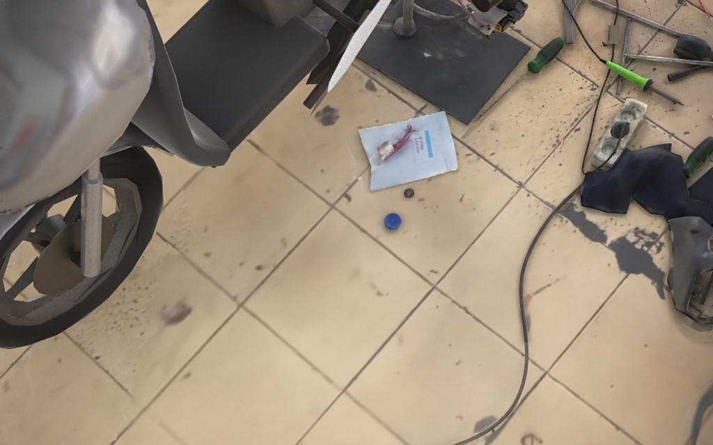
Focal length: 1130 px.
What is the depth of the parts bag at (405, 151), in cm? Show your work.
Physical span ≈ 19.4 cm
Edges: (368, 159), (453, 141)
Apparent span = √((453 − 368)² + (159 − 141)²) = 87 px
Distance from the camera = focal length × physical span / apparent span = 1130 × 19.4 / 87 = 252.0 cm
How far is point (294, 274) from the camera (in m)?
2.444
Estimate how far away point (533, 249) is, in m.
2.397
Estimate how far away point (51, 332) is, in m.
2.357
